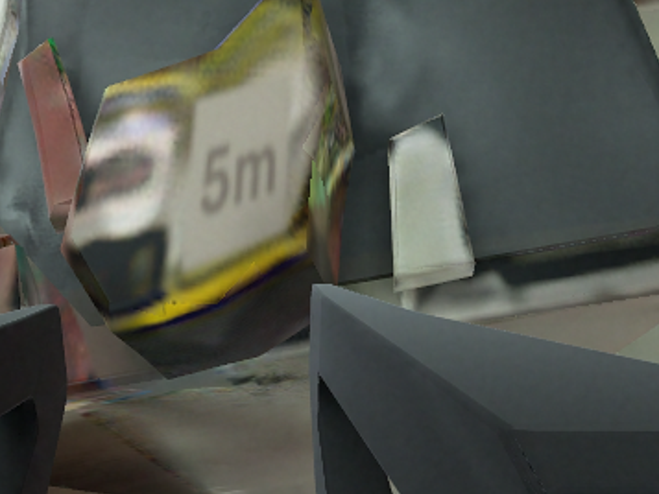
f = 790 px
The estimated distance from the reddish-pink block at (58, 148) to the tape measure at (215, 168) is 2.2 in.
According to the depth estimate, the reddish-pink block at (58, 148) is 8.2 in from the camera.
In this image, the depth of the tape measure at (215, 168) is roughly 7.2 in.
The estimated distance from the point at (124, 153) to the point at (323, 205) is 2.0 in.
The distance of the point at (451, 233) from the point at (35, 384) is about 5.3 in.
